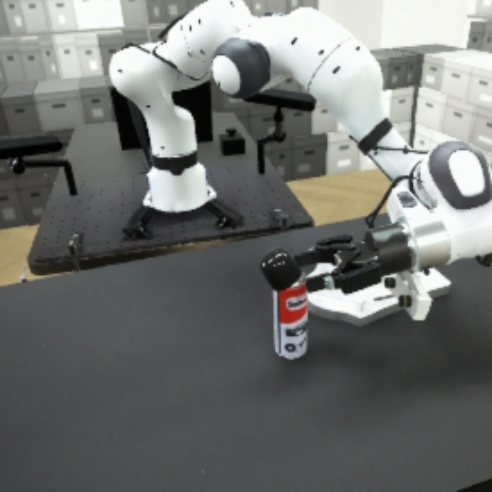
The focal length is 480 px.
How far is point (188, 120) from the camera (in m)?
1.144
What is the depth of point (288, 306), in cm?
73.1
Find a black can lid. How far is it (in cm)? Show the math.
Position in the image: (276, 260)
Opposite edges: (268, 251), (291, 286)
Size in pixels = √((291 − 268)² + (286 − 251)²) = 42 px
Actual size ≈ 6.1 cm
Distance from the camera = focal length × actual size / size in pixels = 480 × 6.1 / 42 = 69.7 cm
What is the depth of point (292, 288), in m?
0.717
